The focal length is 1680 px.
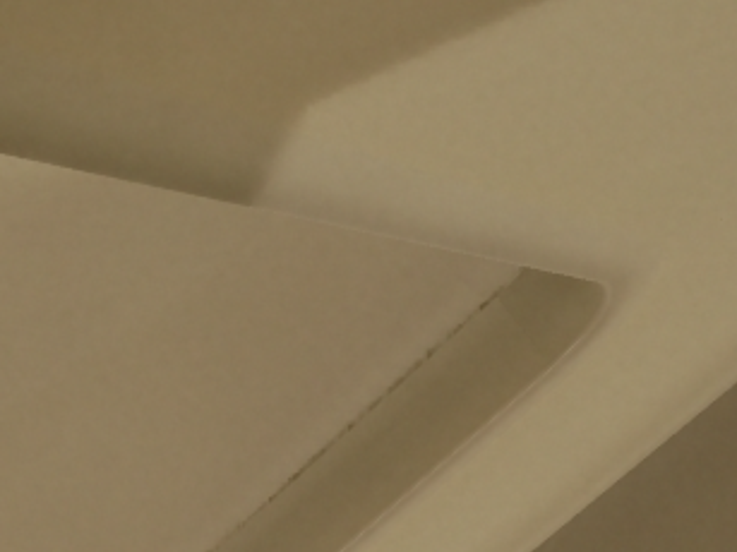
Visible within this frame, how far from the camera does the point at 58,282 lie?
36.0 centimetres

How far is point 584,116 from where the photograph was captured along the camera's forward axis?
22.6 centimetres

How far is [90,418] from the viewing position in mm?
360

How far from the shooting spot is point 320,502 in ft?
1.11

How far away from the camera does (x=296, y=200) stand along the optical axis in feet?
0.64

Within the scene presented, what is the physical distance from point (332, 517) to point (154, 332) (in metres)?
0.06

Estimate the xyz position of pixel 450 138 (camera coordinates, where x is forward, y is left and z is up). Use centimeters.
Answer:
(20.6, -1.0, 1.7)

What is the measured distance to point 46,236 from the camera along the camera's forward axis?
0.36 meters

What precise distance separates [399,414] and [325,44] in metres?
0.17

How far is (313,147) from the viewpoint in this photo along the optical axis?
187 millimetres

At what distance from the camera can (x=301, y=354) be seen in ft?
1.12

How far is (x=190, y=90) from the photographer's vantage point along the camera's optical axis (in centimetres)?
16.2

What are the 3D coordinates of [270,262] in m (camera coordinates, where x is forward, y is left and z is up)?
(0.343, 0.020, 0.003)

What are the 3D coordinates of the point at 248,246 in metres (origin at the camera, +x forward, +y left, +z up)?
(0.344, 0.025, 0.006)
